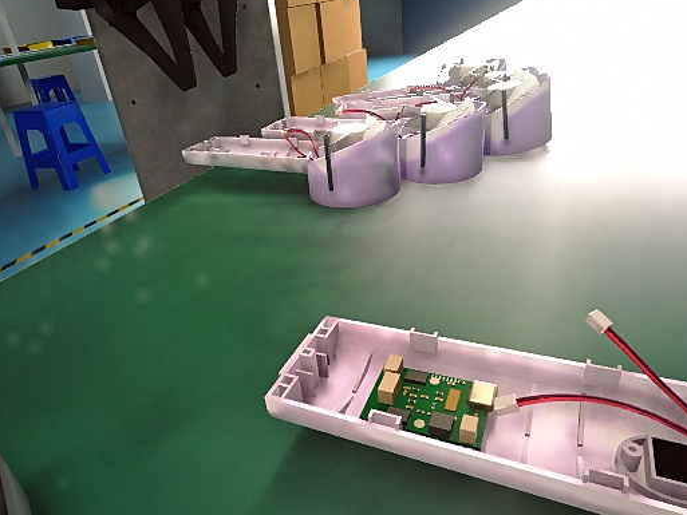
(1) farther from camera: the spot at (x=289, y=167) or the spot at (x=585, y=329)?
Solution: spot at (x=289, y=167)
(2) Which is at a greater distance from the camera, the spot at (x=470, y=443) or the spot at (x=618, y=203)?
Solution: spot at (x=618, y=203)
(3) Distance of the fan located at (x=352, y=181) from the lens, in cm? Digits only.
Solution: 31.4
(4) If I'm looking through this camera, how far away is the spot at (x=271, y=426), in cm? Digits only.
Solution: 16.3
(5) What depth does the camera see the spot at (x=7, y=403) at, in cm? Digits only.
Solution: 18.4
